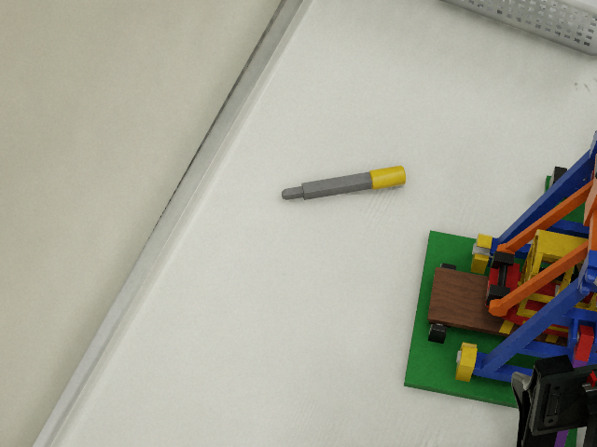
Q: Report the depth value at the grey rod located at x=374, y=180.
A: Around 1184 mm.
Q: Which of these is closer to the viewer: pixel x=493, y=277 or pixel x=542, y=108?
A: Pixel x=493, y=277.
Q: I'd like to know which is nearer the camera: pixel x=452, y=12 or pixel x=434, y=318.
A: Pixel x=434, y=318.
Q: Tell me the distance from the viewpoint to pixel x=517, y=50.
A: Around 1306 mm.
Q: please estimate depth for pixel x=164, y=291
A: Around 1126 mm.
Q: What's the z-distance of pixel x=130, y=265 from the camera?
A: Around 1143 mm.
